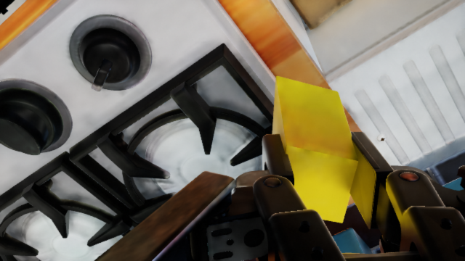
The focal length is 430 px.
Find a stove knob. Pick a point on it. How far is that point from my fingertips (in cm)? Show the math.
Where the fingertips would meet: at (312, 154), depth ≈ 17.1 cm
Stove knob: at (38, 121), depth ≈ 27.4 cm
Ahead = object depth − fingertip depth = 27.4 − 17.1 = 10.3 cm
Right of the fingertips ≈ -15.6 cm
Down from the fingertips ≈ -1.5 cm
Straight-line distance = √(ahead² + right² + down²) = √(10.3² + (-15.6)² + (-1.5)²) = 18.8 cm
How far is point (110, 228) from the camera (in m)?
0.326
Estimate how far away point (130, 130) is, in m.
0.297
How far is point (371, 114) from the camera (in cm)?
31.4
